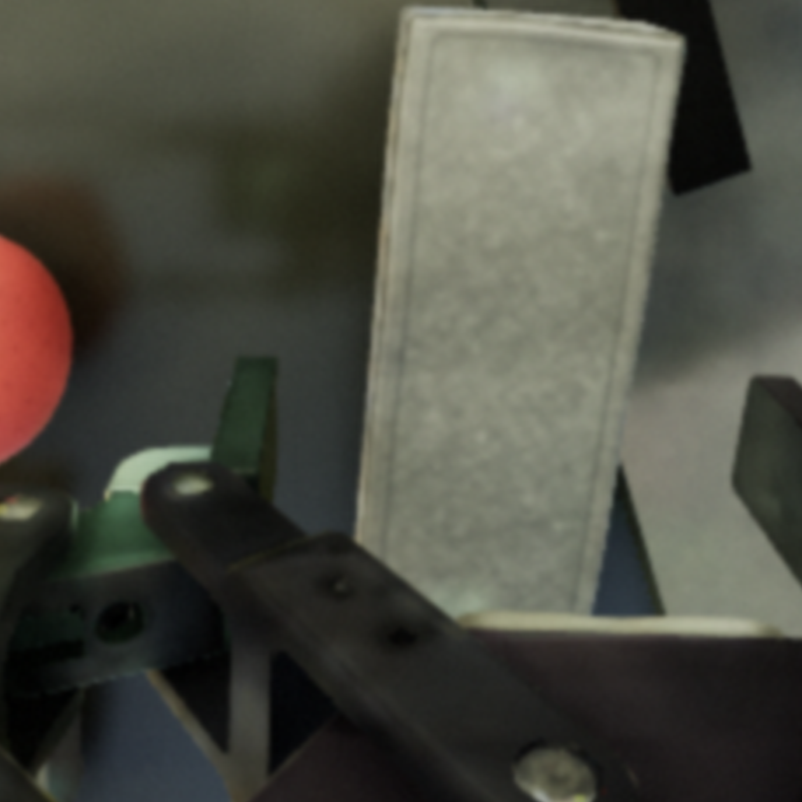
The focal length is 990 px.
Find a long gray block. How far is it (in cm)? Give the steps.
Pixel: (509, 148)
Edge pixels: (375, 302), (640, 330)
Span in pixels = sqrt((640 - 375)**2 + (330 - 302)**2) = 266 px
Real span ~ 5.0 cm
Depth = focal length * real span / span in pixels = 990 * 5.0 / 266 = 18.6 cm
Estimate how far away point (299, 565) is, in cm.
9.5
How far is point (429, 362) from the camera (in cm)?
18.5
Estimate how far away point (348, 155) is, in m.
0.202
